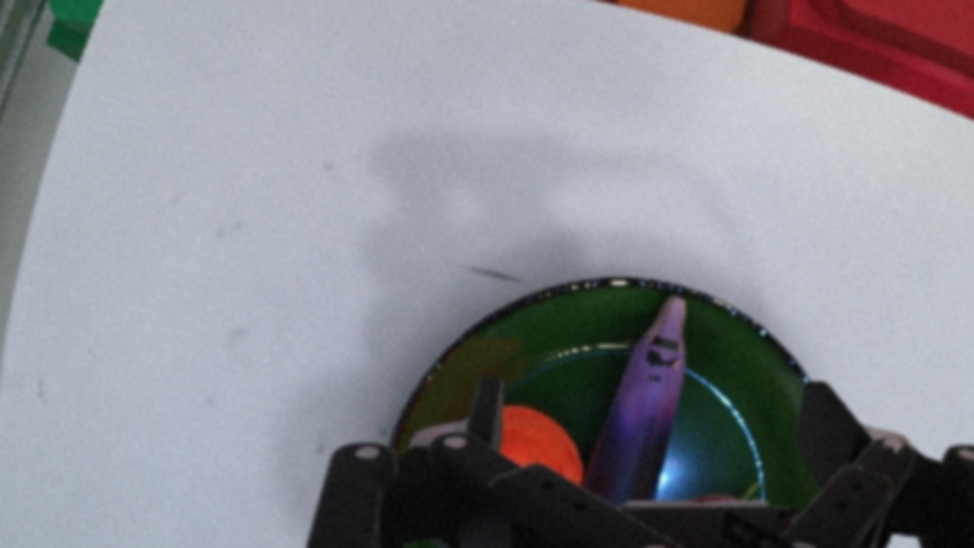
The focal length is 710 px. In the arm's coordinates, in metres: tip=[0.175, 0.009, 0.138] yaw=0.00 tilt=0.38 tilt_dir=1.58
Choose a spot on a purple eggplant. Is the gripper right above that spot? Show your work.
Purple eggplant: at (652, 379)
Going straight down, the gripper lands at: (610, 376)
Offset right in the picture: about 0.016 m
Offset up in the picture: about 0.000 m
Picture right, in the arm's axes = (cos(yaw), sin(yaw)) = (cos(0.00), sin(0.00)) = (1.000, 0.000)
Picture up, in the arm's axes = (-sin(yaw), cos(yaw)) = (0.000, 1.000)
Move = offset right * picture right + offset up * picture up = 0.016 * (1.000, 0.000) + 0.000 * (0.000, 1.000) = (0.016, 0.000) m
Target = tip + move = (0.175, 0.009) + (0.016, 0.000) = (0.191, 0.009) m
Distance to move = sqrt(0.016^2 + 0.000^2) = 0.016 m
Lined up (within 0.02 m)? 0.016 < 0.02, so yes
